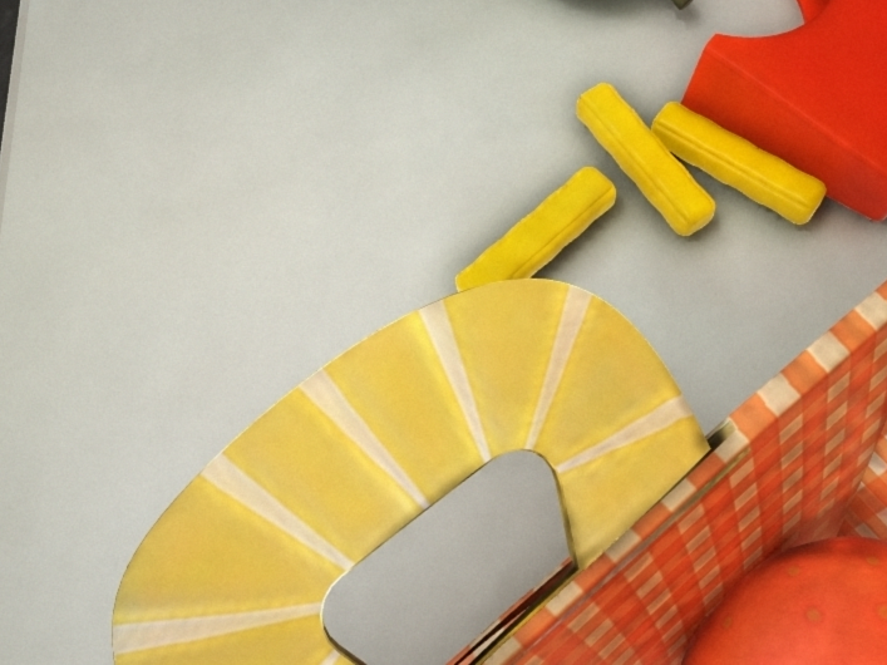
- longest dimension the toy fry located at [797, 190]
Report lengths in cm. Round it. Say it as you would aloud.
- Five centimetres
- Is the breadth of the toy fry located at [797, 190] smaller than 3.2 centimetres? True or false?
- True
